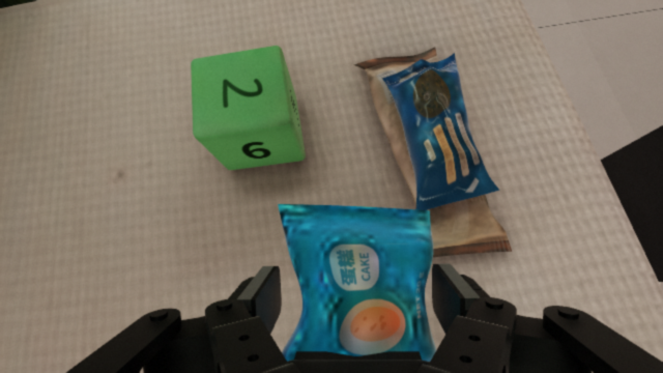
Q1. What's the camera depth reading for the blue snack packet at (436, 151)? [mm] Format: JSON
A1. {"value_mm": 230}

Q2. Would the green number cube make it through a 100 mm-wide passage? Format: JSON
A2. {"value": true}

